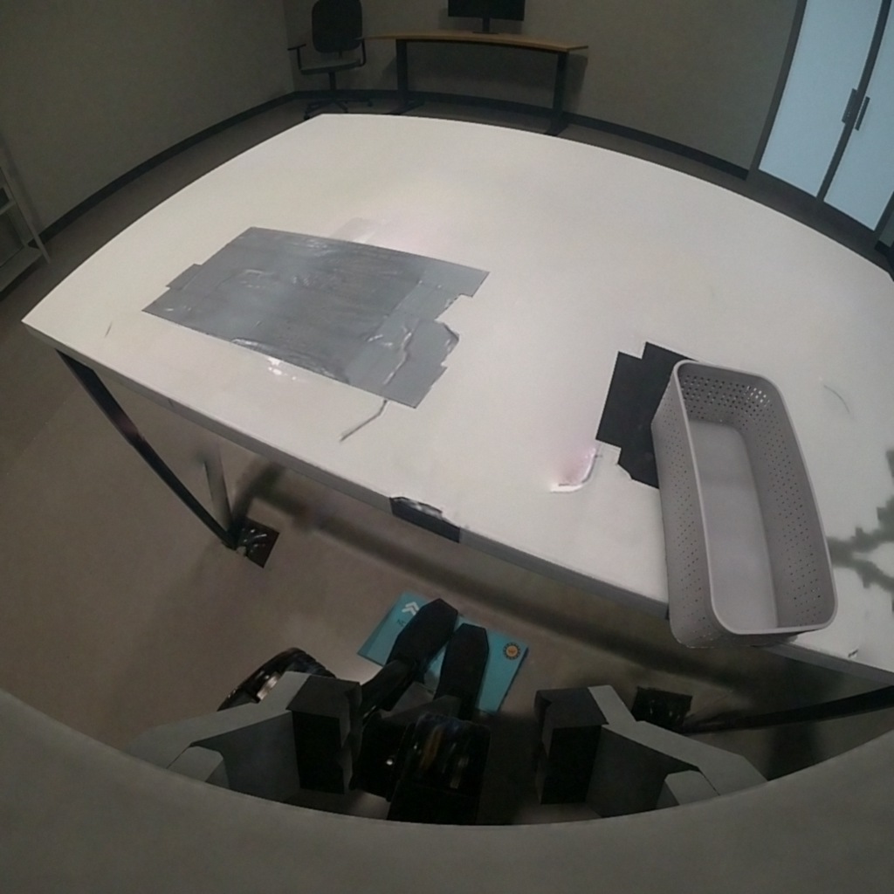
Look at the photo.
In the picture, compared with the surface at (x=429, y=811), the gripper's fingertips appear higher.
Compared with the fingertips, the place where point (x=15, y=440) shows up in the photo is higher.
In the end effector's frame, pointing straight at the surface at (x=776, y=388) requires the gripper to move up.
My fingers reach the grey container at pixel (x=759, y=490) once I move 21 centimeters right, 3 centimeters up and 18 centimeters forward.
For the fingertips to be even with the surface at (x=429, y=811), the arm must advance 26 centimeters.
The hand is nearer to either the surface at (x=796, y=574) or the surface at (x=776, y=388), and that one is the surface at (x=796, y=574).
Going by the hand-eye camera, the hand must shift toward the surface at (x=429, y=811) down.
